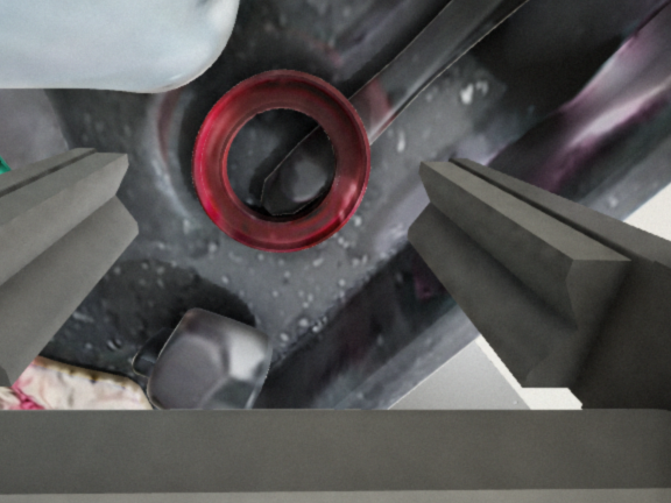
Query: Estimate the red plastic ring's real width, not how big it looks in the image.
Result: roughly 5.8cm
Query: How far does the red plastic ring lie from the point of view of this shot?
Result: Approximately 11.5cm.
